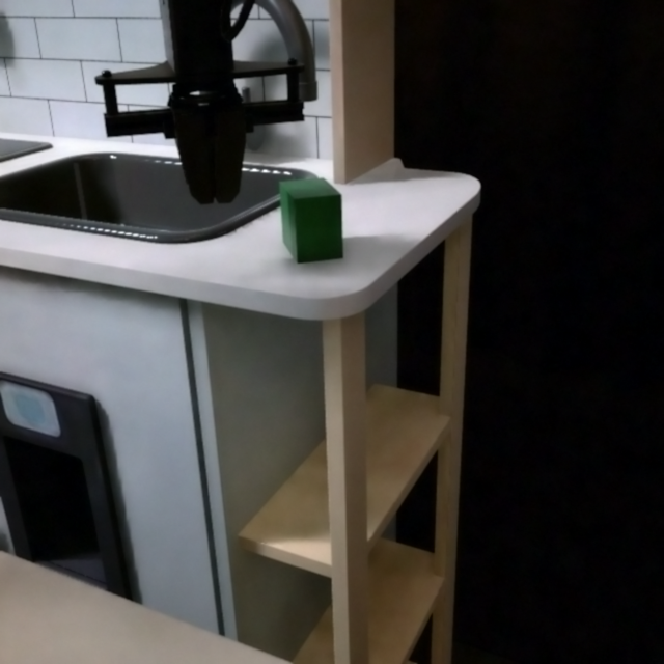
The spot at (38, 628) and the spot at (78, 220) differ in depth, and the closer of them is the spot at (38, 628).
The green block near (319, 204) is at a depth of seventeen inches.
The spot at (532, 167) has a depth from the camera of fifty-two inches.
Measured point to point, the green block near (319, 204) and the spot at (78, 220) are seven inches apart.
From the look of it, the spot at (404, 330) is sixty-four inches from the camera.
The distance separating the spot at (404, 330) and the spot at (38, 628) is roughly fifty-one inches.
Measured from the camera, the closer of the spot at (245, 473) and the spot at (477, 227) is the spot at (245, 473).
